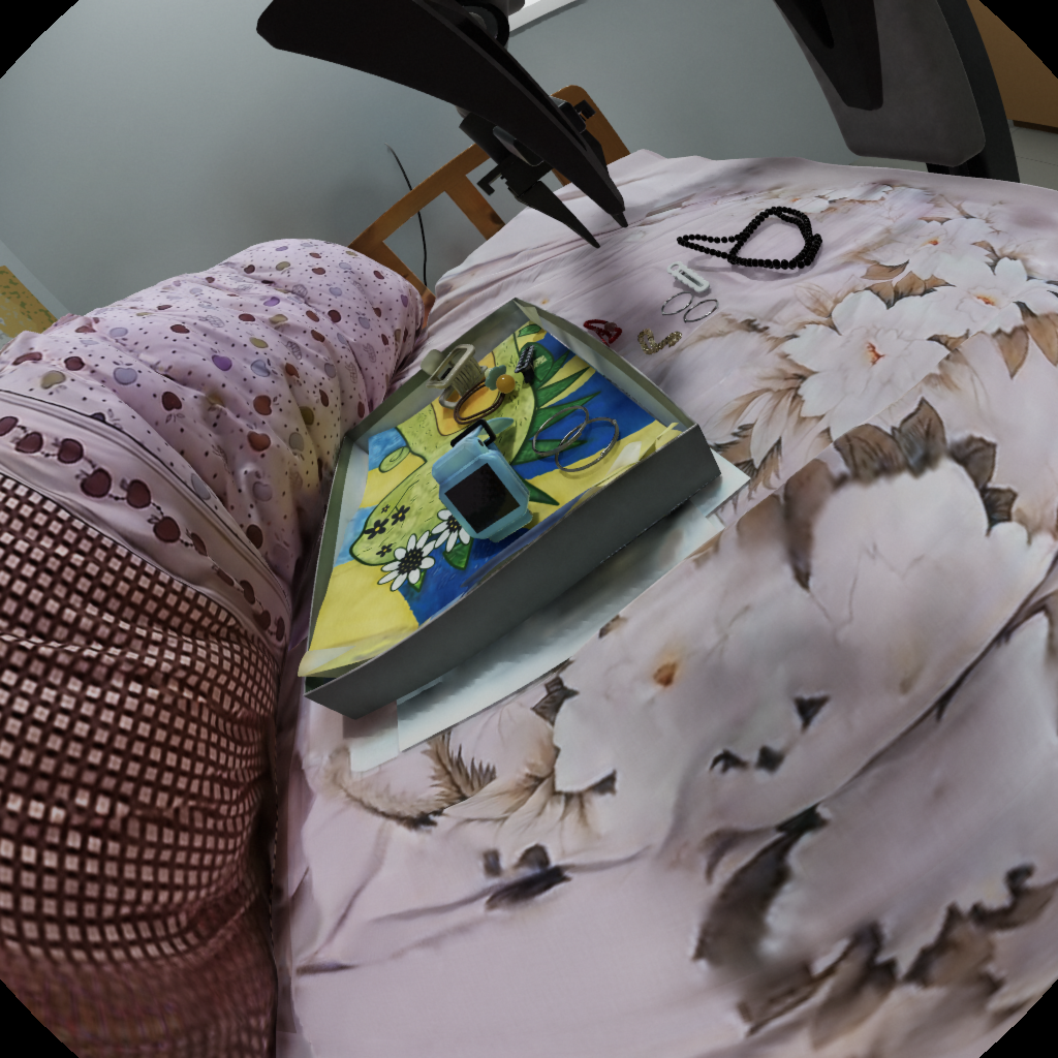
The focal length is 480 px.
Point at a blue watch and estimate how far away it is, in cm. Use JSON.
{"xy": [487, 496], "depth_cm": 26.7}
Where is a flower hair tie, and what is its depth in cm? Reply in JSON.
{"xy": [503, 385], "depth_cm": 39.0}
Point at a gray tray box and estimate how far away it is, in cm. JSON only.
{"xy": [450, 640], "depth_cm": 23.4}
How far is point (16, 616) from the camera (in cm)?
12.0
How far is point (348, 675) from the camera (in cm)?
23.3
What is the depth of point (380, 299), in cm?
61.1
